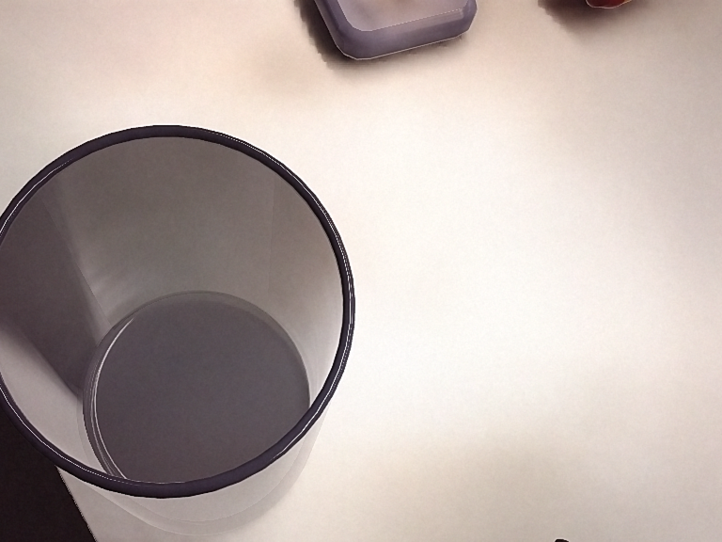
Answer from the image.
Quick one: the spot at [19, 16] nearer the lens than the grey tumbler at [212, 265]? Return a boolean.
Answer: False
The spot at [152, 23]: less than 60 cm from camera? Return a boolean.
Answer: True
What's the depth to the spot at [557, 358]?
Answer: That's 27.8 cm.
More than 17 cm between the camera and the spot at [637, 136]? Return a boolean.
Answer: True
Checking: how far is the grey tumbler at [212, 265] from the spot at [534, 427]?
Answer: Approximately 11.0 cm.
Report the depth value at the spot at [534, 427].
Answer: Looks like 26.8 cm.
